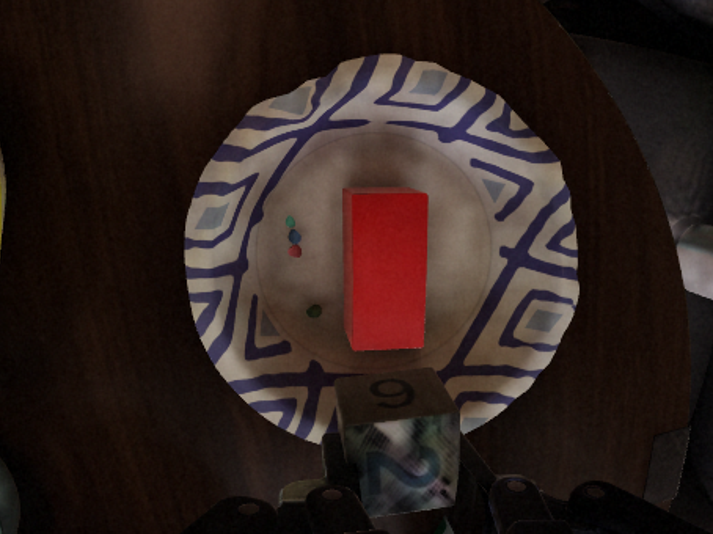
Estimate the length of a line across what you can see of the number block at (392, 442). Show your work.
Real size ≈ 3.0 cm
Edges: (344, 449), (460, 434)
Size in the image = √((460 − 344)² + (449 − 434)²) = 117 px
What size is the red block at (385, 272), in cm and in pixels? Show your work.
Real size ≈ 6.1 cm
Edges: (385, 187), (385, 350)
Size in the image = 350 − 187 = 163 px
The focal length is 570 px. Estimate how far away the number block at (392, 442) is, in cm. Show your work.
Distance = focal length × real size ÷ size in the image = 570 × 3.0 ÷ 117 = 14.6 cm
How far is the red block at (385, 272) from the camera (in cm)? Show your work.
Distance = focal length × real size ÷ size in the image = 570 × 6.1 ÷ 163 = 21.3 cm
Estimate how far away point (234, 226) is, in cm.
20.7
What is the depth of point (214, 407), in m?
0.256
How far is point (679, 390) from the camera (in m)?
0.259
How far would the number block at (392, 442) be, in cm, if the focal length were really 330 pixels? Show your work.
Distance = focal length × real size ÷ size in the image = 330 × 3.0 ÷ 117 = 8.5 cm
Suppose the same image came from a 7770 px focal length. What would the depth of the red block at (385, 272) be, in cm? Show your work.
Distance = focal length × real size ÷ size in the image = 7770 × 6.1 ÷ 163 = 290.8 cm
